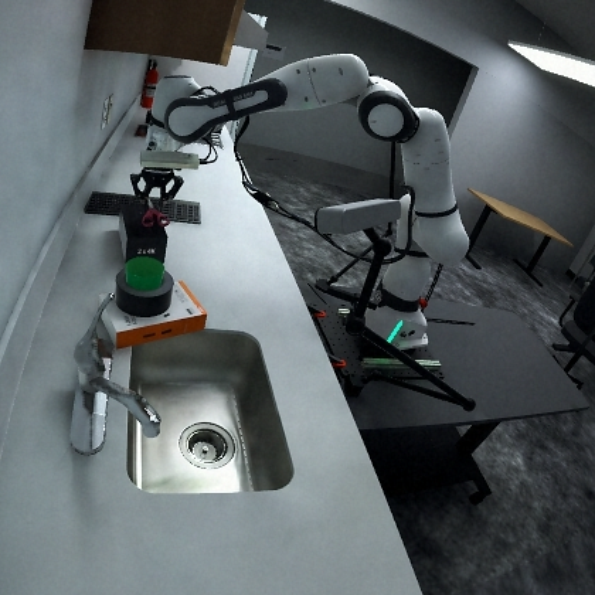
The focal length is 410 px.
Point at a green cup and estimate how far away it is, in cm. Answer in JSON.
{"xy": [152, 272], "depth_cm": 80.1}
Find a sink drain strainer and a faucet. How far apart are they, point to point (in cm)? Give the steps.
Sink drain strainer: pixel (197, 445), depth ≈ 84.2 cm
Faucet: pixel (143, 411), depth ≈ 47.5 cm
Gap in the image plane ≈ 13.8 cm
Depth gap = 84.2 - 47.5 = 36.7 cm
Distance = sqrt(gap in the image plane^2 + depth gap^2) = sqrt(13.8^2 + 36.7^2) = 39.2 cm
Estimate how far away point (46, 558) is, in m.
0.419
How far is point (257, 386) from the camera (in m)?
0.880
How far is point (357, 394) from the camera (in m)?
0.984
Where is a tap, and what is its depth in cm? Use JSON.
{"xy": [85, 434], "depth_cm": 56.9}
